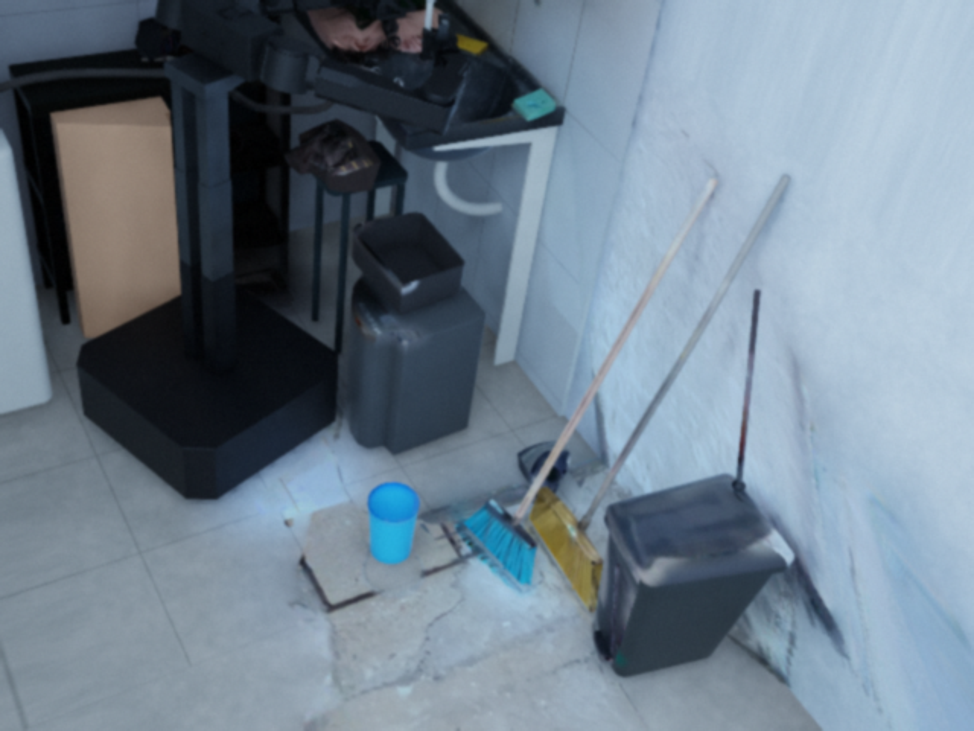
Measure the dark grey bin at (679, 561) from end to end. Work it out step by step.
Actual span ≈ 53.3 cm
Endpoints: (598, 596), (788, 546)
Span in pixels = √((788 - 598)² + (596 - 546)²) = 196 px
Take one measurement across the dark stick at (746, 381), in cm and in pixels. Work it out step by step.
Actual span ≈ 51.0 cm
Endpoints: (738, 491), (754, 292)
Span in pixels = √((754 - 738)² + (491 - 292)²) = 200 px
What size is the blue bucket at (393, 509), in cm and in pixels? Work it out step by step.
Actual span ≈ 22.7 cm
Endpoints: (393, 483), (393, 563)
Span in pixels = 563 - 483 = 80 px
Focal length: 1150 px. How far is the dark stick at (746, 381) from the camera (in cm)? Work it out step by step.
Distance = focal length · actual span / span in pixels = 1150 · 51.0 / 200 = 293.2 cm
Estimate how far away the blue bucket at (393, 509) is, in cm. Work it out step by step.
Distance = focal length · actual span / span in pixels = 1150 · 22.7 / 80 = 326.3 cm
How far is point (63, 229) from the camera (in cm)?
391.1
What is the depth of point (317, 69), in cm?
277.1
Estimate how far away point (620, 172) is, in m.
3.23
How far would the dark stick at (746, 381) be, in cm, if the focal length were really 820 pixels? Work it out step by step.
Distance = focal length · actual span / span in pixels = 820 · 51.0 / 200 = 209.1 cm
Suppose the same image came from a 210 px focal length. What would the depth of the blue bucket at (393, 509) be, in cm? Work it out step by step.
Distance = focal length · actual span / span in pixels = 210 · 22.7 / 80 = 59.6 cm
